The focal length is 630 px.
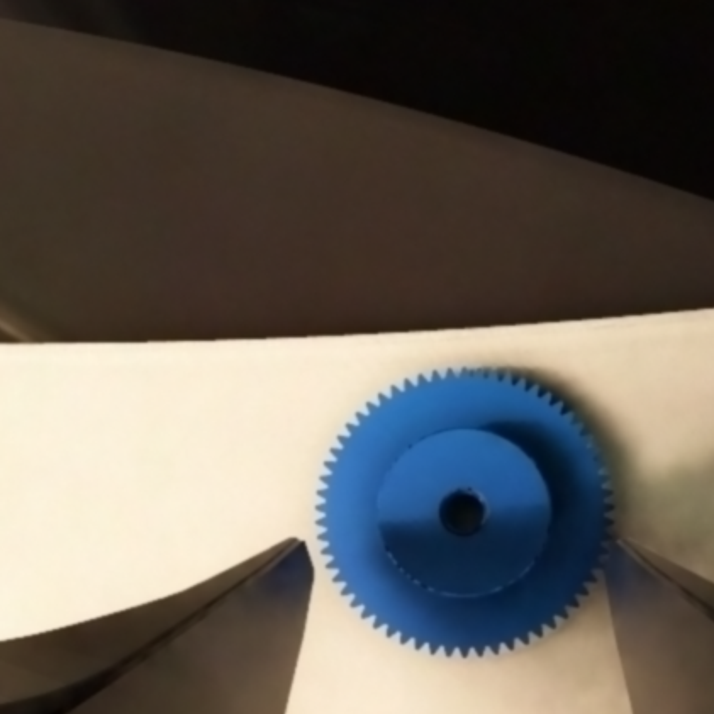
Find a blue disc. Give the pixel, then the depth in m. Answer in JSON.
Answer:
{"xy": [409, 523], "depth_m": 0.117}

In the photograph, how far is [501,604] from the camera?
0.392 ft

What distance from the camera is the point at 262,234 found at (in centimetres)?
16.9

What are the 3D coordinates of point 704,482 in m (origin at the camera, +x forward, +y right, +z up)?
(0.127, 0.078, -0.032)

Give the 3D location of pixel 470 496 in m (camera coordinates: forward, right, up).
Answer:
(0.136, 0.024, -0.031)

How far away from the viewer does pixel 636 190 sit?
0.15 m

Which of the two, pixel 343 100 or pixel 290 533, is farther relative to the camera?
pixel 343 100

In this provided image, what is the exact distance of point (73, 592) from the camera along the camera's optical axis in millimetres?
145

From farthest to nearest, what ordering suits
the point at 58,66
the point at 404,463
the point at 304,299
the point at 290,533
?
the point at 58,66 > the point at 304,299 > the point at 290,533 > the point at 404,463

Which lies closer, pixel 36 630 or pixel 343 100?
pixel 36 630

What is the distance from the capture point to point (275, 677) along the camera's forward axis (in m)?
0.09

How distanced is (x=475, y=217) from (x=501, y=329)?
0.03 meters

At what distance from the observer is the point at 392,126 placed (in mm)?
172

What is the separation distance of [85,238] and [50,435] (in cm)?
6.1

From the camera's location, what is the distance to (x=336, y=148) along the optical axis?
17.3 cm

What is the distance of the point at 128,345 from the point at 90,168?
6.8cm

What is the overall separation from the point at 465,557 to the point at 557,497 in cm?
2.4

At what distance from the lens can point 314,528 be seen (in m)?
0.14
